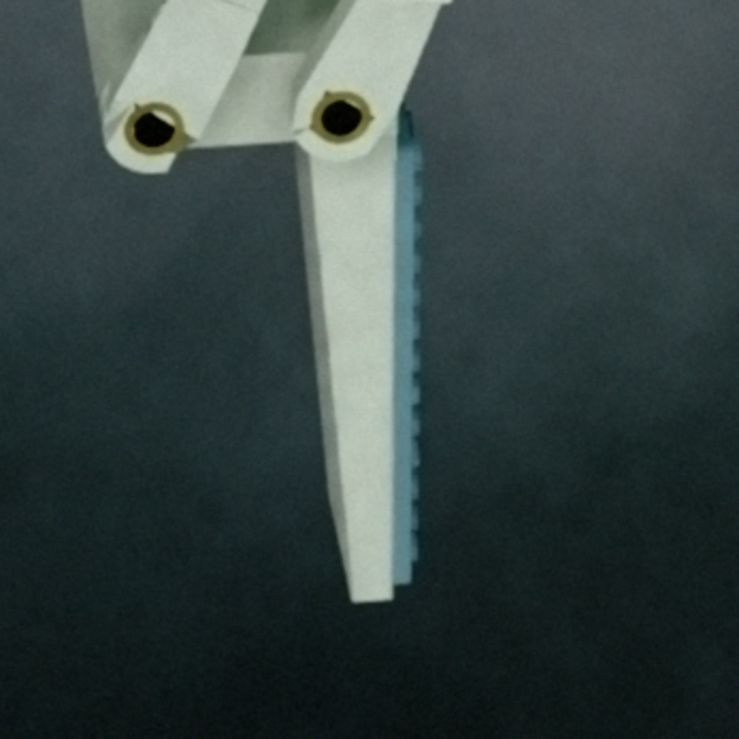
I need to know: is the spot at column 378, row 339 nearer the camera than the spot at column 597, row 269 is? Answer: yes
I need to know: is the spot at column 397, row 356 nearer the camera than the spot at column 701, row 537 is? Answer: yes
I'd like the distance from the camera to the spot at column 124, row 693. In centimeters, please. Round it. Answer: 69 cm
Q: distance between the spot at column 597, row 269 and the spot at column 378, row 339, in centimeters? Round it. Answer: 29 cm
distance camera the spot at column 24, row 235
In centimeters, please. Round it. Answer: 73 cm
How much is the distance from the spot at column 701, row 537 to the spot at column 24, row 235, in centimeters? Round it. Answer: 12 cm
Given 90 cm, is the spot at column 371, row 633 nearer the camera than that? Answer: yes
